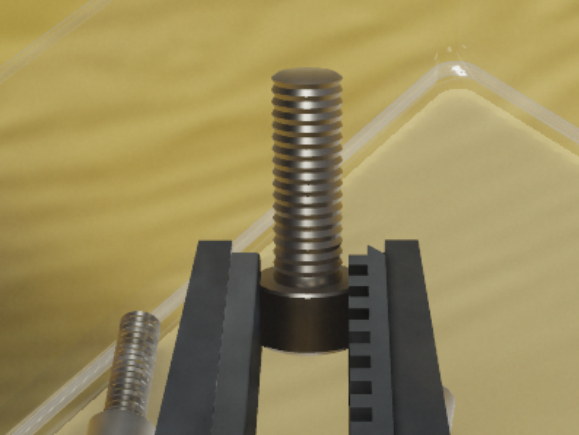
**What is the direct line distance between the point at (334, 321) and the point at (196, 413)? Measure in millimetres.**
26mm.

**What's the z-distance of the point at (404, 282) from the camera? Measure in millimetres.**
158mm.

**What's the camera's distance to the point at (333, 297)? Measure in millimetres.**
161mm.

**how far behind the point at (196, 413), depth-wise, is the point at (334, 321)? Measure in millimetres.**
21mm.

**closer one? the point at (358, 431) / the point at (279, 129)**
The point at (358, 431).

